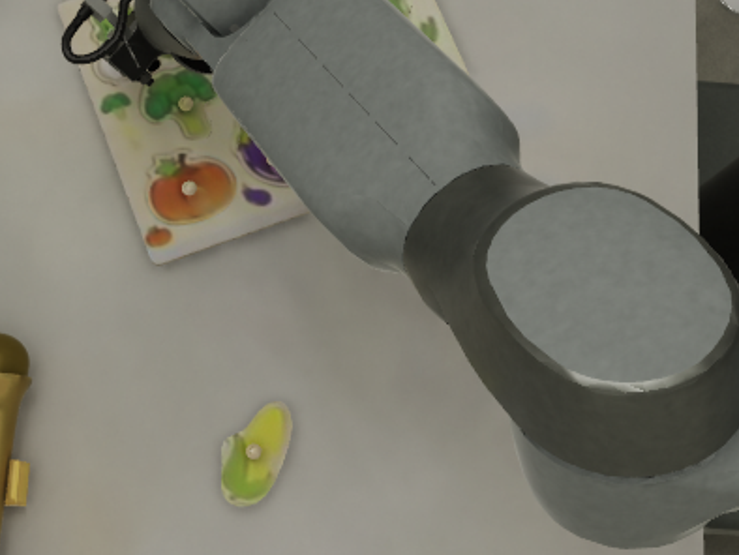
the depth at the wooden vegetable puzzle board at <263, 207> in cm? A rough figure will do. Digits only.
=> 97
From where this photo was taken, how far away is the spot at <522, 439> in cm? A rough figure will do. Digits only.
=> 47
Work out how far the spot at <610, 347> is from the camera's viewpoint. Answer in cm. A rough figure will do. Digits only.
=> 42
I'd like the distance from the camera to the spot at <606, 344>. Answer in cm. A rough figure will do. Digits only.
=> 42
What depth does the camera see the spot at <451, 83> at in cm? A rough figure will do. Digits only.
=> 55
Can you measure the spot at <708, 310> to the wooden vegetable puzzle board at <263, 207> in cm? A rough figure will do. Digits only.
=> 59
Range to the spot at <708, 310> in cm? A rough figure will do. Digits only.
=> 42
For the spot at <248, 120> and the spot at <708, 197>, which is farther from the camera?
=> spot at <708, 197>
